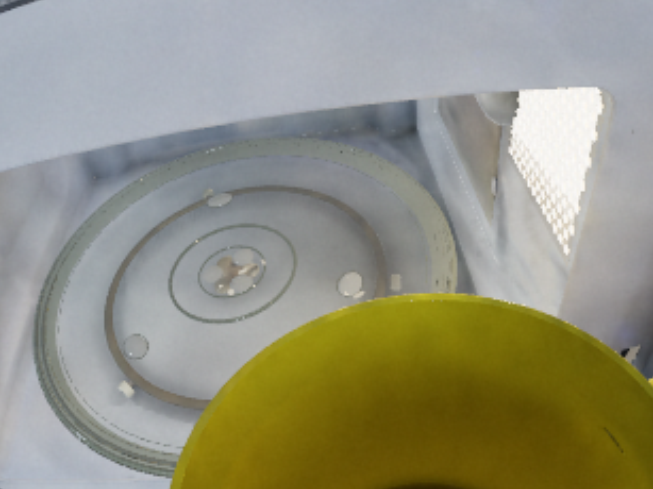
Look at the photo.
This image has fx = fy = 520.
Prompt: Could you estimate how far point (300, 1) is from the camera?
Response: 8.9 centimeters

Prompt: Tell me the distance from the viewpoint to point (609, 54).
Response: 9.7 centimeters

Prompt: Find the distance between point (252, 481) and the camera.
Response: 9.2 centimeters

